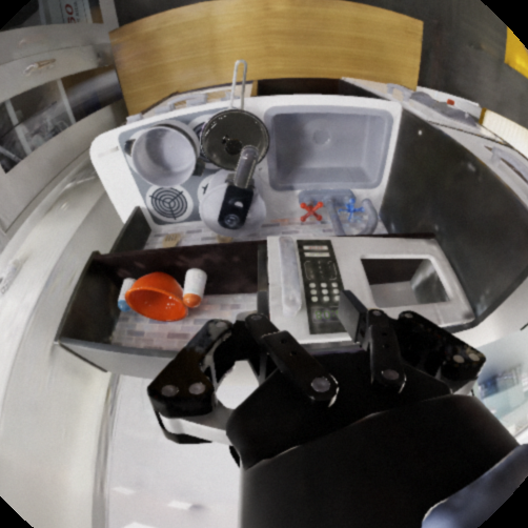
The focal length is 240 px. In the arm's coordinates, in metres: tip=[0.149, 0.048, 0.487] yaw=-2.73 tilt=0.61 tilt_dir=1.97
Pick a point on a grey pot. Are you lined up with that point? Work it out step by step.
Grey pot: at (153, 153)
Going straight down, the gripper lands at: (273, 123)
Offset right in the image ≈ -0.245 m
Offset up in the image ≈ -0.028 m
Image right, in the arm's axes = (cos(yaw), sin(yaw)) = (cos(-2.73), sin(-2.73)) = (-0.916, -0.400)
Image up, in the arm's axes = (-sin(yaw), cos(yaw)) = (0.400, -0.916)
Move = offset right × image right + offset up × image up = -0.245 × (-0.916, -0.400) + (-0.028) × (0.400, -0.916) = (0.213, 0.124) m
Target = tip + move = (0.149, 0.048) + (0.213, 0.124) = (0.362, 0.172) m
Length of the move = √(0.213² + 0.124²) = 0.246 m
Lined up (within 0.02 m)? 0.246 ≥ 0.02, so no
